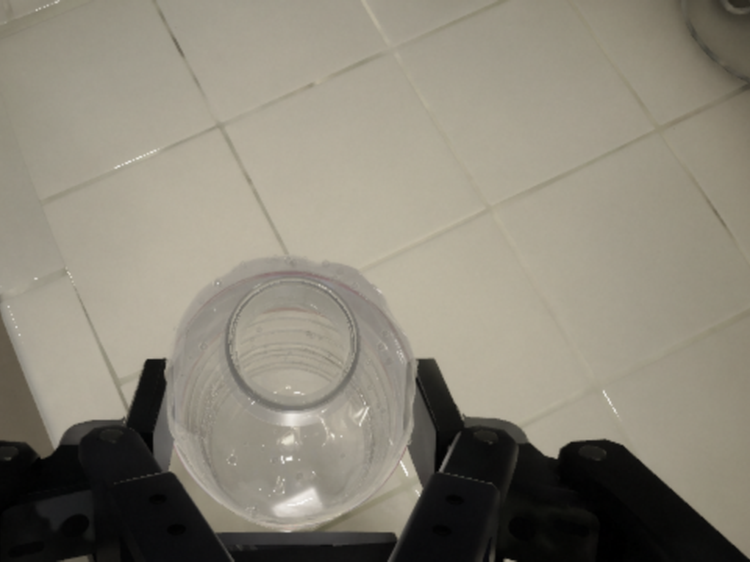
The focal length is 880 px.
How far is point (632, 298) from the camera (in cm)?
47.3
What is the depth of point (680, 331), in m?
0.468
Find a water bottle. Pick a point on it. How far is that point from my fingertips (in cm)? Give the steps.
Where the fingertips would meet: pixel (288, 387), depth ≈ 21.9 cm
Water bottle: pixel (328, 362), depth ≈ 32.3 cm
Ahead = object depth - fingertip depth = 32.3 - 21.9 = 10.4 cm
Right of the fingertips ≈ 1.8 cm
Down from the fingertips ≈ 0.4 cm
Distance = sqrt(ahead^2 + right^2 + down^2) = sqrt(10.4^2 + 1.8^2 + 0.4^2) = 10.6 cm
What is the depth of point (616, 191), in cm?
49.0
